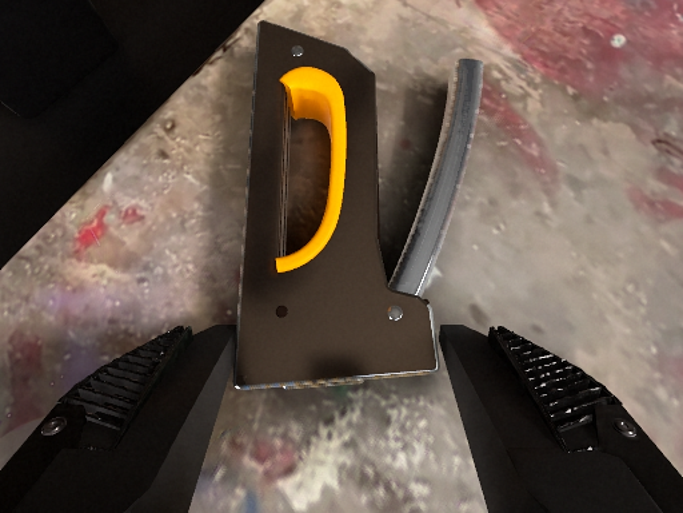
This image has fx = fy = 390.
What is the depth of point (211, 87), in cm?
20.5
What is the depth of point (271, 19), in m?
0.216
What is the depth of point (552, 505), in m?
0.082
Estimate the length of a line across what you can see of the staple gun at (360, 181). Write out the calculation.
Actual span ≈ 14.0 cm
Opposite edges: (346, 384), (368, 68)
Span in pixels = √((368 - 346)² + (384 - 68)²) = 317 px
